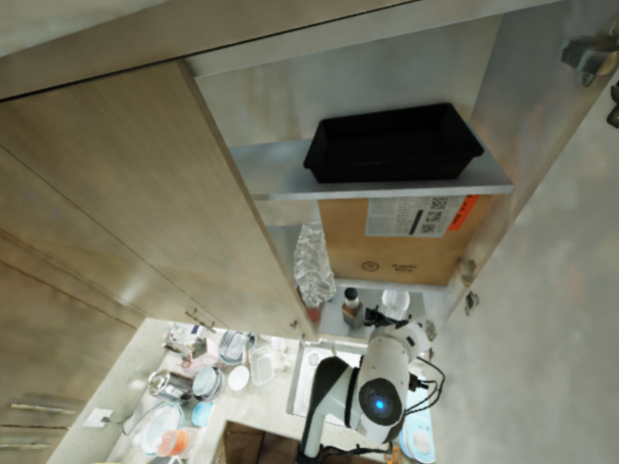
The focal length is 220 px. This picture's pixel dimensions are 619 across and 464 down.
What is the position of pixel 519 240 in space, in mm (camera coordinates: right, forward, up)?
(271, 277, -10)

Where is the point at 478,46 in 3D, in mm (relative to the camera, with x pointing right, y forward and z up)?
(295, 375, 326)

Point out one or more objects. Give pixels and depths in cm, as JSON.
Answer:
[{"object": "crumpled wrapping", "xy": [313, 266], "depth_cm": 54.4}, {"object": "cabinet door", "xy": [42, 221], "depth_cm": 54.2}, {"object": "clear container", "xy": [264, 371], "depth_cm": 136.9}, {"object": "black tray", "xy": [345, 158], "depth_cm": 44.5}]

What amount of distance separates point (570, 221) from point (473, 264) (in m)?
0.251

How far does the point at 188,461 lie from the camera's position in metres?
1.148

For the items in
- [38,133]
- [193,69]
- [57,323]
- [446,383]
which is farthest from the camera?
[57,323]

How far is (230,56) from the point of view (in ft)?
0.740

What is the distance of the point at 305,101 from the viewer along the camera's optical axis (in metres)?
0.494

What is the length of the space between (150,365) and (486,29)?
2.132 metres

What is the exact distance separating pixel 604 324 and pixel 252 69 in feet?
2.074

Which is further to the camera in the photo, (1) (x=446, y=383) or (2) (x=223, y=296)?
(2) (x=223, y=296)

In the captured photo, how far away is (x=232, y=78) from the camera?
488mm

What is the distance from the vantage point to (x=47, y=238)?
23.95 inches

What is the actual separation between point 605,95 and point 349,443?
1469mm

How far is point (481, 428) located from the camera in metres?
0.364

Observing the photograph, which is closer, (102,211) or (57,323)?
(102,211)

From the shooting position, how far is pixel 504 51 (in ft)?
1.115

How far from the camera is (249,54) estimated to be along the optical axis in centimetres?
22.1
